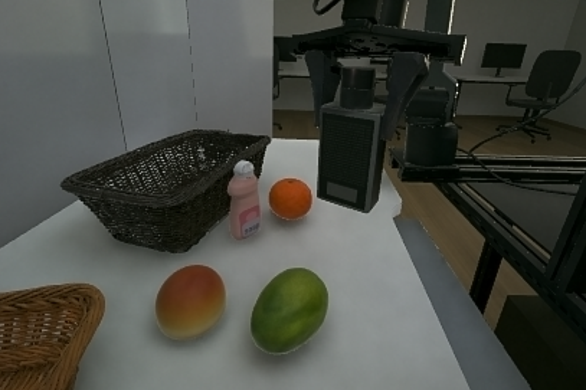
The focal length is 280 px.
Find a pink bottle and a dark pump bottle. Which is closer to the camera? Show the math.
Pink bottle: at (239, 222), depth ≈ 40.4 cm
Dark pump bottle: at (341, 120), depth ≈ 26.3 cm
Comparison: 26.3 < 40.4
Closer to the camera: dark pump bottle
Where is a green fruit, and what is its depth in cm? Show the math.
Pixel: (290, 317)
Opposite edges: (264, 287), (312, 336)
Size in the image = √((312 − 264)² + (336 − 287)²) = 69 px
Actual size ≈ 6.1 cm
Depth = focal length × actual size / size in the image = 280 × 6.1 / 69 = 24.8 cm
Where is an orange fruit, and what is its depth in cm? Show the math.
Pixel: (295, 200)
Opposite edges: (269, 199), (312, 199)
Size in the image = 312 − 269 = 43 px
Actual size ≈ 6.9 cm
Depth = focal length × actual size / size in the image = 280 × 6.9 / 43 = 44.9 cm
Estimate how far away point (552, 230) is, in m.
0.422
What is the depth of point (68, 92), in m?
0.495
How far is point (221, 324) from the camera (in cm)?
29.2
